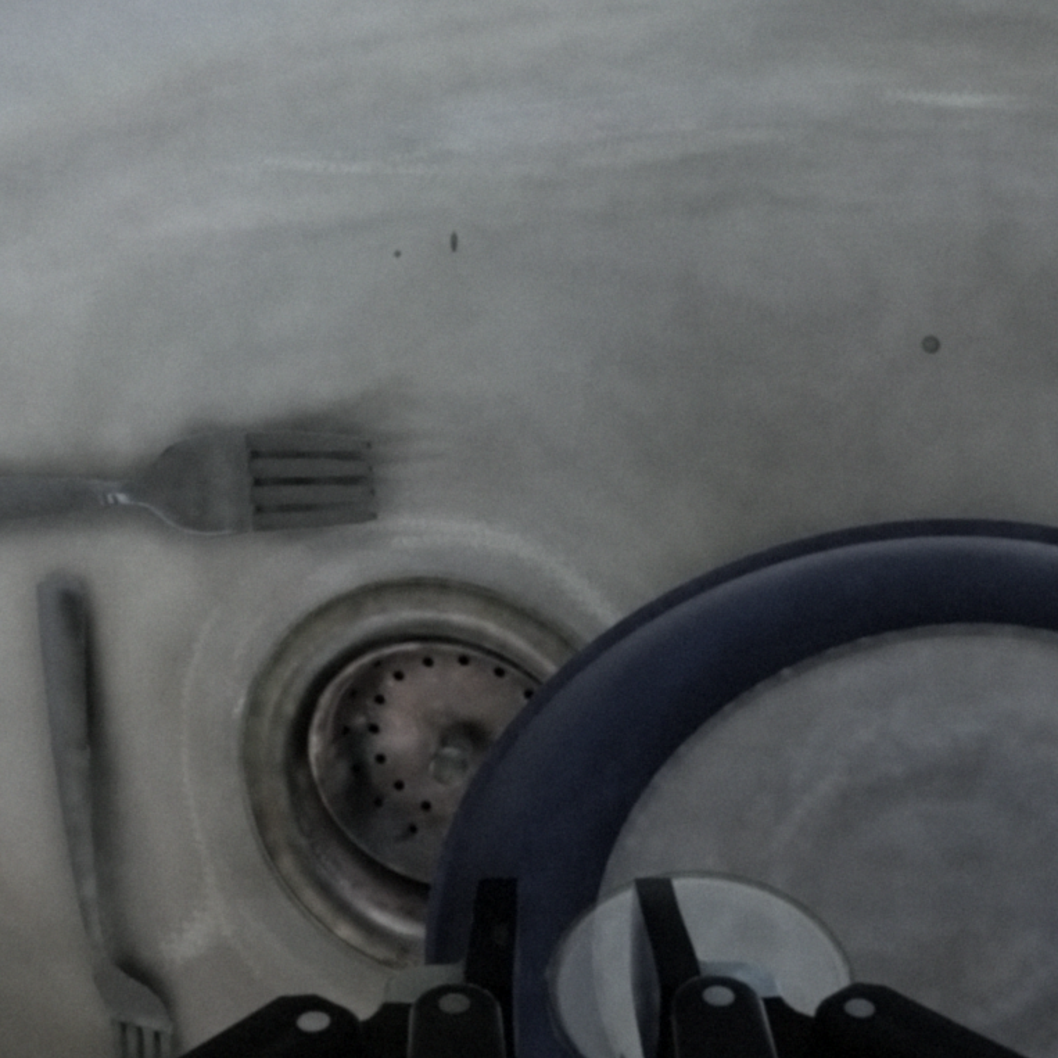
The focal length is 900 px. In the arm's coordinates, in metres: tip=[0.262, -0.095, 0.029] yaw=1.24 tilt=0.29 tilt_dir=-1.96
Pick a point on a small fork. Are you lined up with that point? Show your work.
Small fork: at (119, 1007)
Where the gripper would land: (612, 846)
Error right in the picture ≈ -0.163 m
Error up in the picture ≈ -0.093 m
Picture right, in the arm's axes = (cos(yaw), sin(yaw)) = (cos(1.24), sin(1.24)) = (0.325, 0.946)
Picture up, in the arm's axes = (-sin(yaw), cos(yaw)) = (-0.946, 0.325)
Move = error right · picture right + error up · picture up = -0.163 · (0.325, 0.946) + (-0.093) · (-0.946, 0.325) = (0.035, -0.184) m
Target = tip + move = (0.262, -0.095) + (0.035, -0.184) = (0.297, -0.279) m
Length of the move = √(0.035² + (-0.184)²) = 0.187 m
Lined up (within 0.02 m)? 0.187 ≥ 0.02, so no
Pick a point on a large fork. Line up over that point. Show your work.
Large fork: at (210, 491)
Where the gripper would land: (612, 846)
Error right in the picture ≈ -0.109 m
Error up in the picture ≈ 0.077 m
Picture right, in the arm's axes = (cos(yaw), sin(yaw)) = (cos(1.24), sin(1.24)) = (0.325, 0.946)
Picture up, in the arm's axes = (-sin(yaw), cos(yaw)) = (-0.946, 0.325)
Move = error right · picture right + error up · picture up = -0.109 · (0.325, 0.946) + 0.077 · (-0.946, 0.325) = (-0.108, -0.078) m
Target = tip + move = (0.262, -0.095) + (-0.108, -0.078) = (0.154, -0.173) m
Length of the move = √((-0.108)² + (-0.078)²) = 0.133 m
Lined up before moving (within 0.02 m)? 0.133 ≥ 0.02, so no
